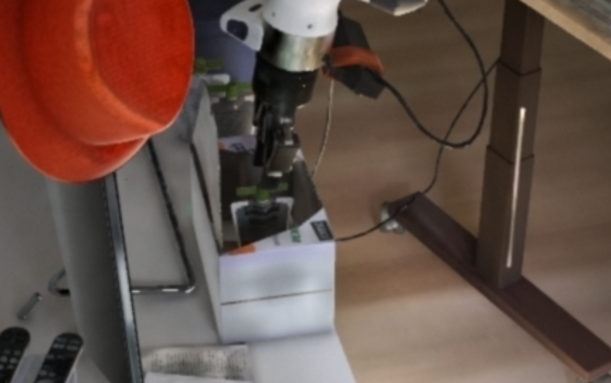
> Say whether the black television at <98, 230> is located less than 300 cm from the camera that shot this. (yes/no)
yes
> Which of these two is further from the camera: the surface at <254, 40>, the surface at <172, 111>?
the surface at <254, 40>
> Give me the depth of the red hat at <48, 65>. (in cm)
143 cm
> What's the camera's distance to the surface at <162, 74> in cm?
148 cm
> How long would a straight line from the red hat at <48, 65> to the surface at <603, 23> be in cm?
110 cm
> What's the z-distance of the surface at <603, 23> from the camera in cm?
231 cm
